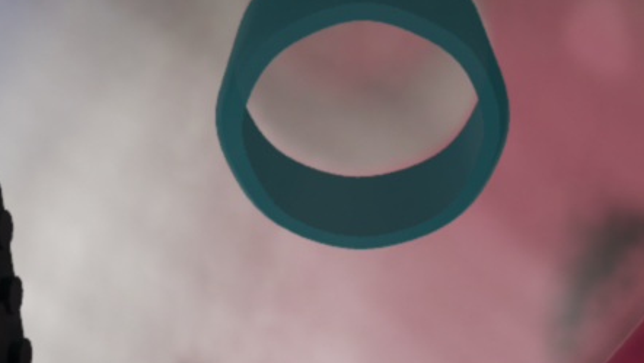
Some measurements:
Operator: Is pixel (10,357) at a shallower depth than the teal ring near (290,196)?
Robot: yes
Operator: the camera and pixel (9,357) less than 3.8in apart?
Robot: yes
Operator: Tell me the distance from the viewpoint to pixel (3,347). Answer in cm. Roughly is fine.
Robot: 8cm
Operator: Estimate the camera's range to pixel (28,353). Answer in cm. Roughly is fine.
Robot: 8cm
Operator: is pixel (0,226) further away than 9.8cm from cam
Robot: no
